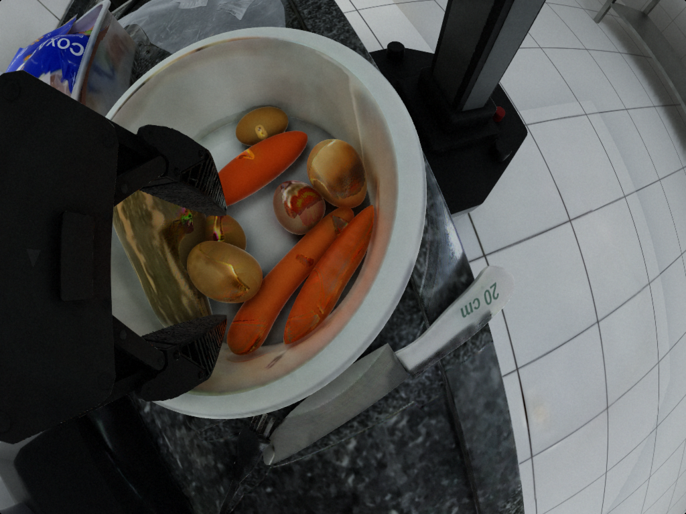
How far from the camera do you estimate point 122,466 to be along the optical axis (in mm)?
168

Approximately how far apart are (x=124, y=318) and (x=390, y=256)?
19.0 cm

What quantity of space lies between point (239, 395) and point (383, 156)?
0.15 metres

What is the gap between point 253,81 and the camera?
0.659 ft

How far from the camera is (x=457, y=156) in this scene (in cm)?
71.4

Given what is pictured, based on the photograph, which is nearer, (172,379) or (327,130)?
(172,379)

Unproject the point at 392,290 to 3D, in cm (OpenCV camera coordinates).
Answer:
(2.3, 1.5, 13.2)

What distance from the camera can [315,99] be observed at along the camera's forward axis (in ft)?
0.67

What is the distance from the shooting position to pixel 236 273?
183mm

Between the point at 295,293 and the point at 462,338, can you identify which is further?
the point at 295,293

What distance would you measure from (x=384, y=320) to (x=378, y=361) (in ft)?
0.27

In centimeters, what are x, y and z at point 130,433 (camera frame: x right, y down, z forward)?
(-20.9, 17.4, 20.0)

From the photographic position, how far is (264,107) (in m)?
0.22

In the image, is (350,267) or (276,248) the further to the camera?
(276,248)

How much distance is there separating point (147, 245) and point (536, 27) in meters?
2.01

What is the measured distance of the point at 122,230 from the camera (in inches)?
6.72

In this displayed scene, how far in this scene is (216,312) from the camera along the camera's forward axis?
0.23 m
